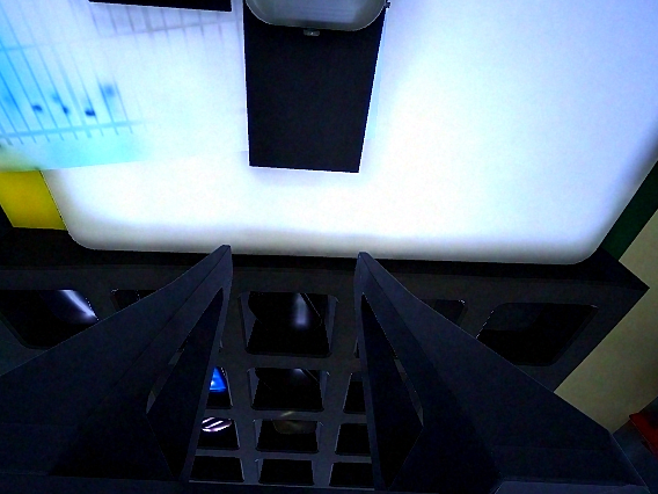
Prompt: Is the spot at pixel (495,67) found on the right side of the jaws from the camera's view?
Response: Yep

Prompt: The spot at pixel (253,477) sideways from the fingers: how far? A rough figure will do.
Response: 0.05 m to the left

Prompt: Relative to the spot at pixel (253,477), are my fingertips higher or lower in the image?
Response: Higher

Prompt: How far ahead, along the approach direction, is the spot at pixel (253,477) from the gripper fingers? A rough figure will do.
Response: 0.04 m

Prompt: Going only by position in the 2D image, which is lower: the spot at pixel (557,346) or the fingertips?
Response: The spot at pixel (557,346)

